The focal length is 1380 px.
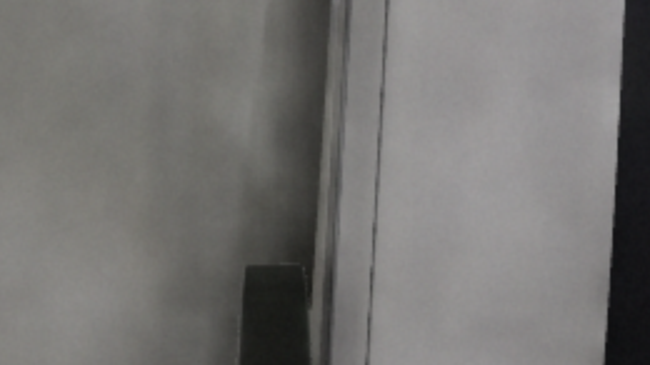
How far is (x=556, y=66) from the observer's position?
0.16m

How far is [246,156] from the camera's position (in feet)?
0.57

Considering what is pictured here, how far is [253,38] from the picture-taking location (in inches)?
6.59

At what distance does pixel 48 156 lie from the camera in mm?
175

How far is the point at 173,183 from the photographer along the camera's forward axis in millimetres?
177

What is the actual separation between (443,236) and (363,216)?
0.01m

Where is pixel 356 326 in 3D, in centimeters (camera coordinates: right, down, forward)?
(0.4, 1.7, 16.3)

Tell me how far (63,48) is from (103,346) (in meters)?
0.04

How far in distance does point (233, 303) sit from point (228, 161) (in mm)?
21

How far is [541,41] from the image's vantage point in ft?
0.52

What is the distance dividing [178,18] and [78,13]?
0.01 meters

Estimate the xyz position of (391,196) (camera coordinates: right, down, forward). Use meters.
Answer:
(0.008, 0.002, 0.159)

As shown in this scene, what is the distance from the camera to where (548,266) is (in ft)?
0.55

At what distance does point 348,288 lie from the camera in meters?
0.16

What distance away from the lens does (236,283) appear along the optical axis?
0.18 meters

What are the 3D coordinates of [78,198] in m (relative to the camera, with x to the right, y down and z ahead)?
(-0.032, 0.002, 0.177)
